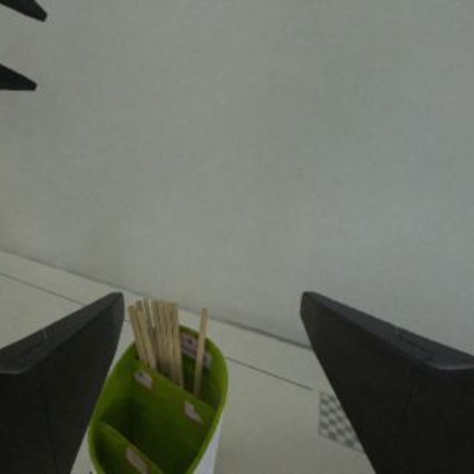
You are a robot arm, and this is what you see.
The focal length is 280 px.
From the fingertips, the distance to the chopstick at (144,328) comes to 0.182 meters.
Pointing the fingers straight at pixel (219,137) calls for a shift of 0.038 meters to the right and 0.082 meters up.
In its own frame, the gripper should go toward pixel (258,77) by 0.093 meters to the right and 0.166 meters up.
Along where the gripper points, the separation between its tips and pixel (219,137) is 0.415 meters.
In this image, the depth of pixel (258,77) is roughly 0.436 meters.
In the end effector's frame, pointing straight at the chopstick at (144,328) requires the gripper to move down.
